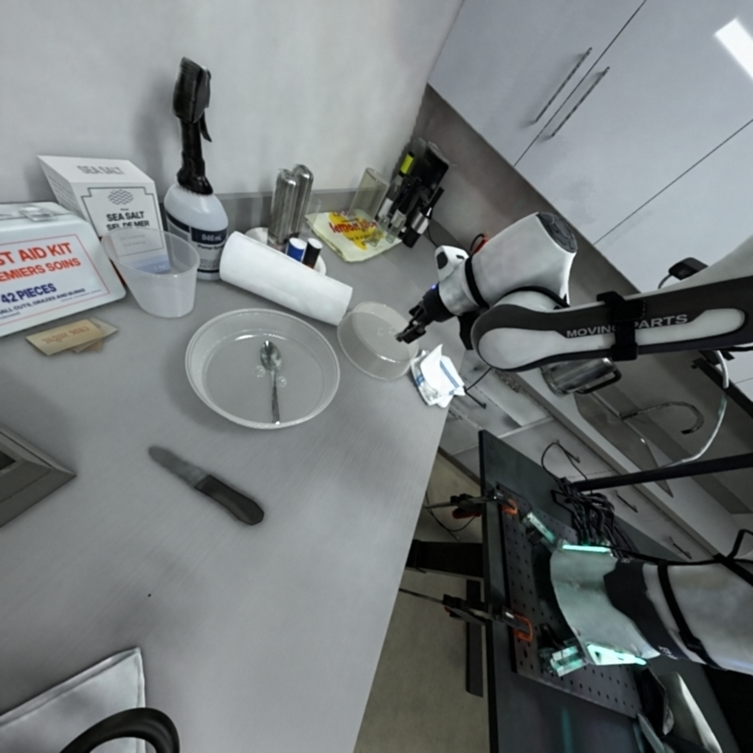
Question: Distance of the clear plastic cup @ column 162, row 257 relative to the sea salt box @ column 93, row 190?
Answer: 11.1 cm.

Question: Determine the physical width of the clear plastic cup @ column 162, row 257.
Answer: 11.8 cm.

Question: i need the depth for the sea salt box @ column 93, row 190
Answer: 31.0 cm.

